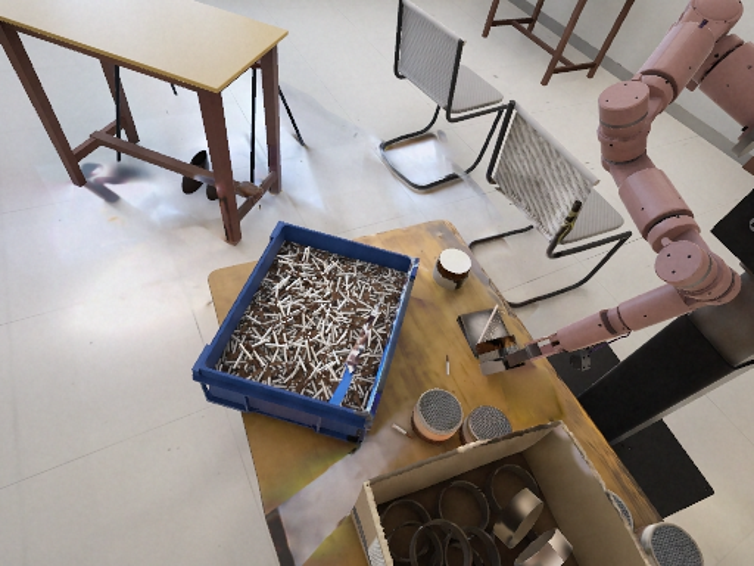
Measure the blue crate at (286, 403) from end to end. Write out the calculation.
Physical size ≈ 37.2 cm
Endpoints: (276, 418), (329, 234)
Size in pixels = √((329 - 276)² + (418 - 234)²) = 191 px
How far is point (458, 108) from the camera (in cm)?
220.1
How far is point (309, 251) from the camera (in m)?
0.92
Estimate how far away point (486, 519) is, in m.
0.69
